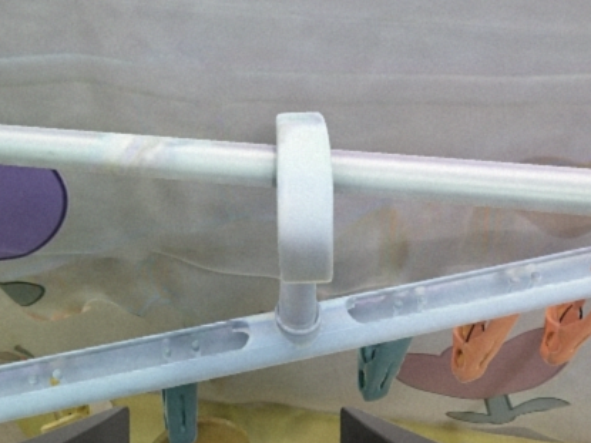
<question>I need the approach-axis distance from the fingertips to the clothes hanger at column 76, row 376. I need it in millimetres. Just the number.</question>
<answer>99</answer>
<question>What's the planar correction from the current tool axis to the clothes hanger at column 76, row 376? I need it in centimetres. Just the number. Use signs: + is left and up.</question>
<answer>(7.2, -3.8)</answer>
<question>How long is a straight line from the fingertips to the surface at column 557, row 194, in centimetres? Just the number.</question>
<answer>10.1</answer>
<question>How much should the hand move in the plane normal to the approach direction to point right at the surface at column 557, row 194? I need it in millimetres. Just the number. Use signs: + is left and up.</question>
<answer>(-85, 46)</answer>
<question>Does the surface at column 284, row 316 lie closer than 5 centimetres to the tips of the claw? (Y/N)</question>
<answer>N</answer>
